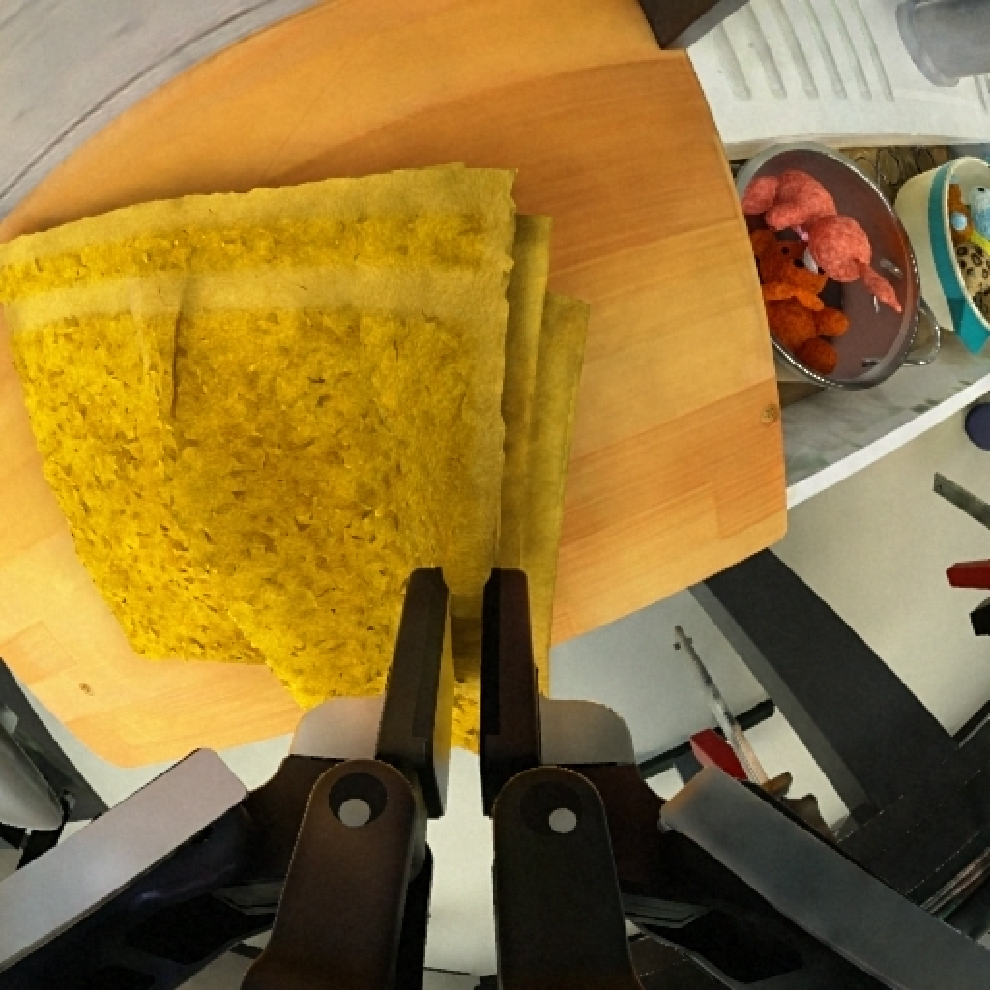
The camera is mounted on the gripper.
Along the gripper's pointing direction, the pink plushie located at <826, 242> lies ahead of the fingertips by 0.139 meters.
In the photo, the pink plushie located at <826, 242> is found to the right of the gripper.
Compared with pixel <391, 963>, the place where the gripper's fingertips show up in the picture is higher.
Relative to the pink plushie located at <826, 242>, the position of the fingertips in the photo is lower.
